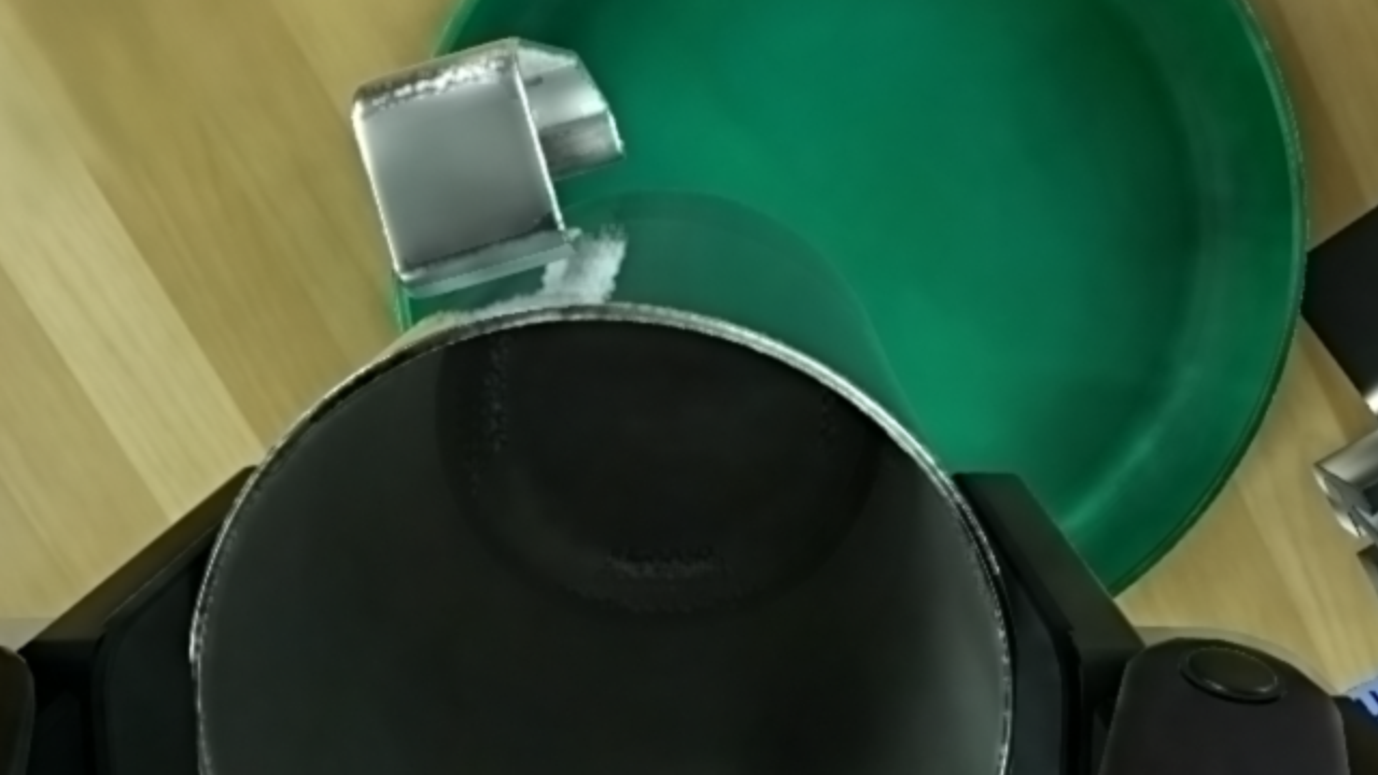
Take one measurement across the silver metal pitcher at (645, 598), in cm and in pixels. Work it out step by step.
Physical size ≈ 6.6 cm
Endpoints: (252, 475), (1015, 714)
Apparent size = √((1015 - 252)² + (714 - 475)²) = 800 px
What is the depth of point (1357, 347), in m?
0.237
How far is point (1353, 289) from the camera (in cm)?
23.5
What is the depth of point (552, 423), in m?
0.166
